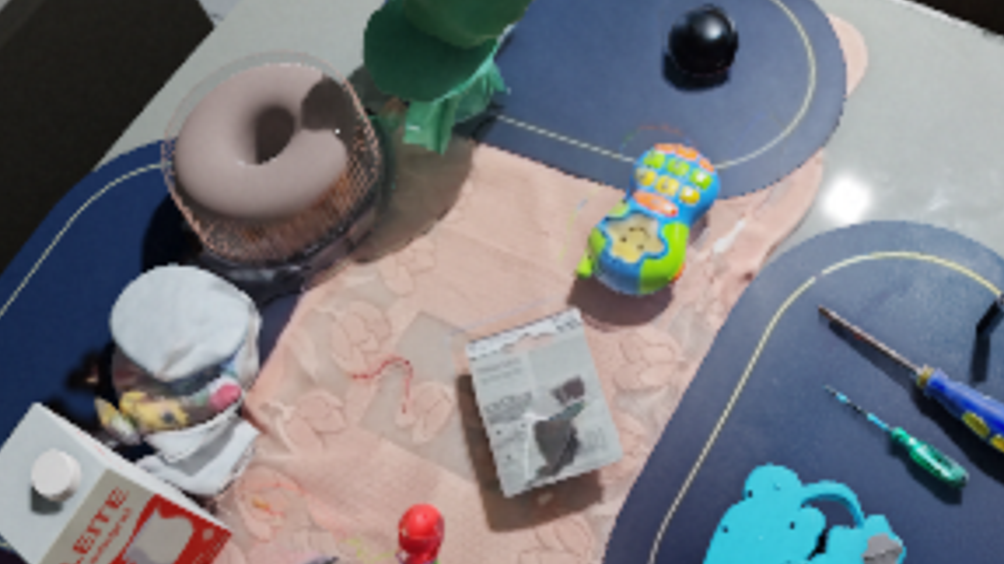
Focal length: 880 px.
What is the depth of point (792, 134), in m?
0.697
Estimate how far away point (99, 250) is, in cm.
76.8
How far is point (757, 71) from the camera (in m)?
0.736
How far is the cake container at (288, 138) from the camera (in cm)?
69.7
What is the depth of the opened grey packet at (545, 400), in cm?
61.0
